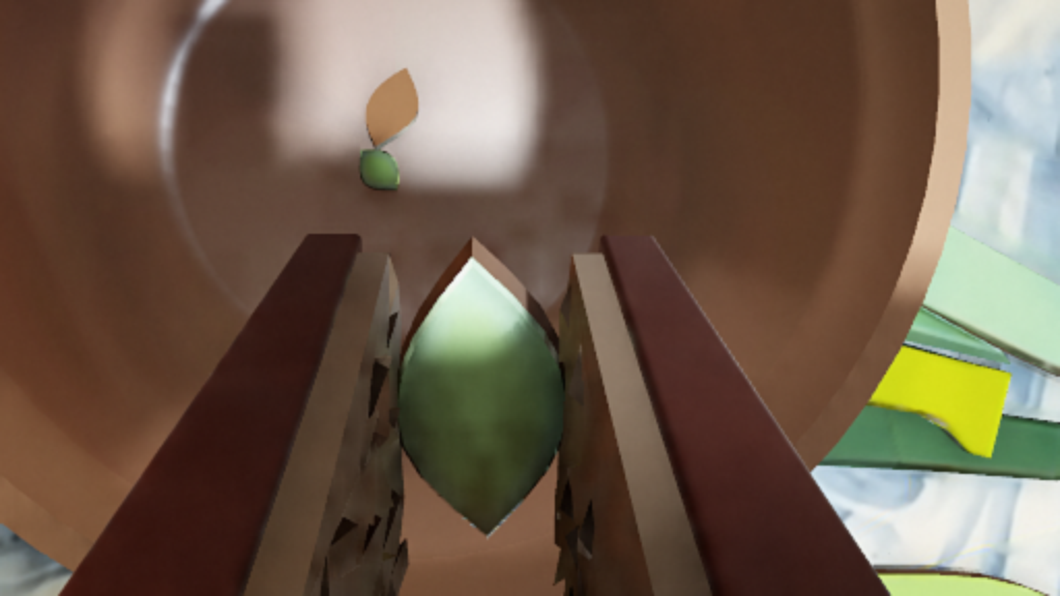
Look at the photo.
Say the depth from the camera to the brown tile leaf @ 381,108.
About 0.255m from the camera.

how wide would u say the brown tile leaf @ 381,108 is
I'd estimate 0.014m.

